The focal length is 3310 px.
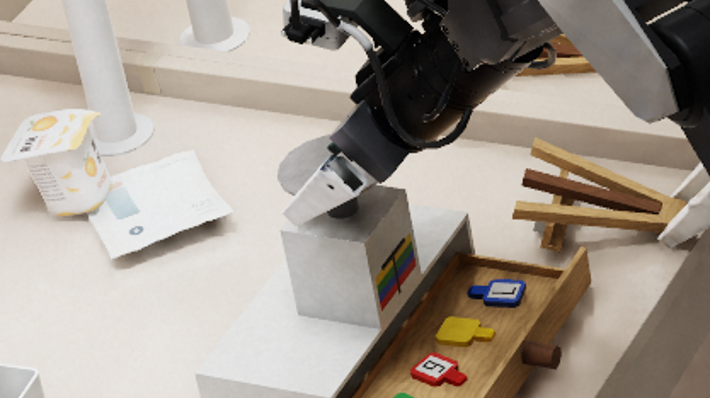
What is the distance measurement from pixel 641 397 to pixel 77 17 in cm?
52.1

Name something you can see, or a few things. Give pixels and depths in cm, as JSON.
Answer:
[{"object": "white flat packet", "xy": [189, 203], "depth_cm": 244.0}, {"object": "red tag", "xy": [438, 366], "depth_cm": 223.7}, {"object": "box-shaped stand", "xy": [327, 368], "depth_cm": 219.7}]

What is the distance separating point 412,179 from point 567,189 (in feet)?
0.51

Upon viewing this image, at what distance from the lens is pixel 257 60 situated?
2.57 meters

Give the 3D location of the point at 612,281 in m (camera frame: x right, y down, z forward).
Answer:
(0.179, 0.058, 2.305)

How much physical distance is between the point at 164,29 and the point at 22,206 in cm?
25.5

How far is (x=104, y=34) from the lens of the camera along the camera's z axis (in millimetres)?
2502

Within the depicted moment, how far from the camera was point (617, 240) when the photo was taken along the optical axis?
2.34 meters

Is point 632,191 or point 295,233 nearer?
point 295,233

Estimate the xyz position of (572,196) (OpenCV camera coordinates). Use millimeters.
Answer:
(154, -2, 2341)

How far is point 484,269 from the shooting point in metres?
2.33

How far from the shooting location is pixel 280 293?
2.28 metres

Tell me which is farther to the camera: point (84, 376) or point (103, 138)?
point (103, 138)

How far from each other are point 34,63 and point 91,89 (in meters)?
0.13

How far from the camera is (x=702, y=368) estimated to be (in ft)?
8.23

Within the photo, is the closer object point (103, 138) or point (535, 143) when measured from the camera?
point (535, 143)

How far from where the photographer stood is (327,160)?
211.6 cm

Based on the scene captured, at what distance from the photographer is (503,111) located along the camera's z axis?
2455 mm
